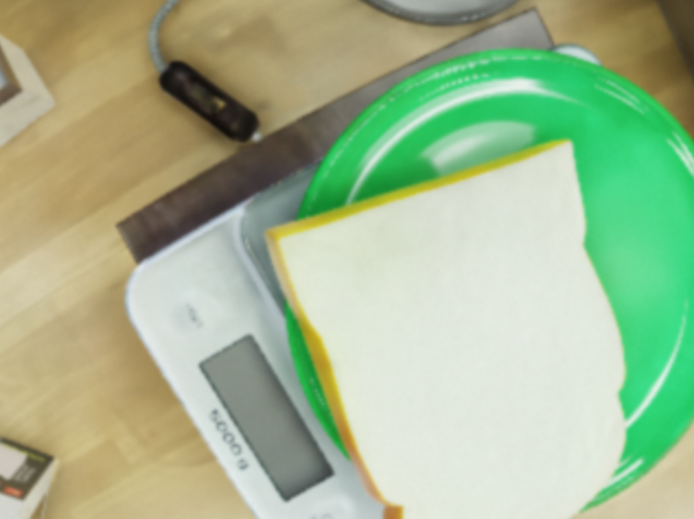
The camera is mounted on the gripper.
depth order the surface at 112,478 vs the bread slice located at 482,373 - farther:
The surface at 112,478
further back: the surface at 594,307 or the inline cable switch located at 202,99:
The inline cable switch located at 202,99
camera depth of the surface at 60,228:
0.411 metres
farther target (the surface at 447,246, the surface at 25,417):
The surface at 25,417
